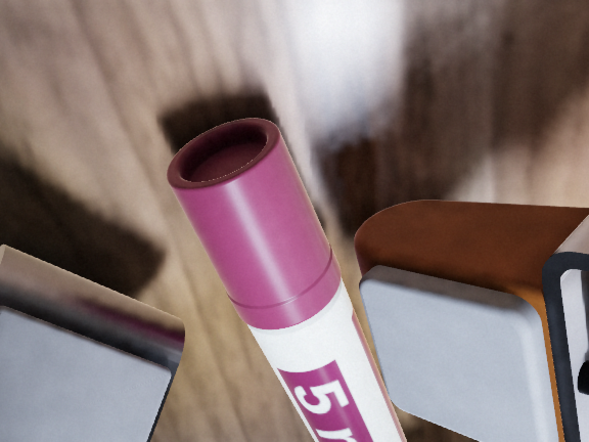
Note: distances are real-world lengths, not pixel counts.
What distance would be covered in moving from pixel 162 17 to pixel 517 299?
0.198ft

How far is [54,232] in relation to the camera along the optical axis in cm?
11.5

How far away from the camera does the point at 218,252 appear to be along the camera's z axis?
3.94 inches

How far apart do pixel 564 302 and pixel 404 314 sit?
20 millimetres

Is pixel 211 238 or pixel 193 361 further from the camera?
pixel 193 361

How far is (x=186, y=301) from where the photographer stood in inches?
4.97

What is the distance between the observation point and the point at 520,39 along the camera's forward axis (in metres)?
0.10

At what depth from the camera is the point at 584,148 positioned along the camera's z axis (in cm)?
11.5

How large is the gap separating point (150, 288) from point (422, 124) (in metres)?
0.06

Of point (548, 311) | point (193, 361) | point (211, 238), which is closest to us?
point (548, 311)

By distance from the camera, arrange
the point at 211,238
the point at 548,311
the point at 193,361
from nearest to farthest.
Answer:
the point at 548,311 < the point at 211,238 < the point at 193,361

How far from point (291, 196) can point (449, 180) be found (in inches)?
1.27

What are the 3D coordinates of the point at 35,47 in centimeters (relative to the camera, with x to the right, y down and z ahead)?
(-3.6, -2.4, 9.8)

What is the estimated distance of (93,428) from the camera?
0.09 meters

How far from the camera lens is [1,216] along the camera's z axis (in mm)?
113

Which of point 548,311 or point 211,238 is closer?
point 548,311

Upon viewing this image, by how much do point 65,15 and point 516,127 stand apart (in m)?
0.07

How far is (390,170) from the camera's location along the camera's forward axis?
0.11 metres

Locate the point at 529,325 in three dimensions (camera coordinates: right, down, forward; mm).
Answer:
(25, 11, 72)

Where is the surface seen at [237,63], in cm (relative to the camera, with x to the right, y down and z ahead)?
(-0.8, -2.3, 10.2)

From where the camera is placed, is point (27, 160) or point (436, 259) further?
point (27, 160)

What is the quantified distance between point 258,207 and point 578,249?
0.141 feet

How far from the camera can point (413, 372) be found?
0.09 metres
